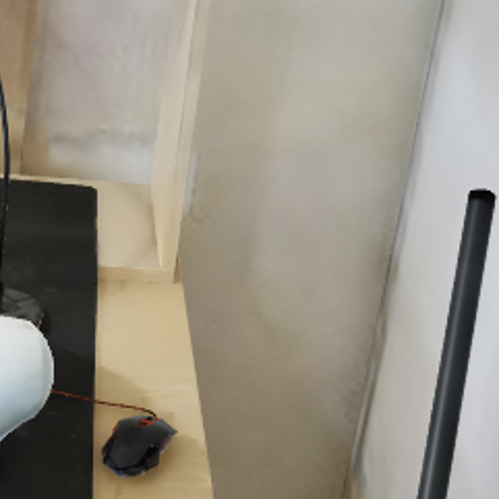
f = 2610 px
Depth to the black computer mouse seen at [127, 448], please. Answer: Roughly 3.03 m
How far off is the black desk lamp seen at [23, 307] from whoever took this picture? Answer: Roughly 3.30 m
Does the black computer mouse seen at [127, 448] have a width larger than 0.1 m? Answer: No
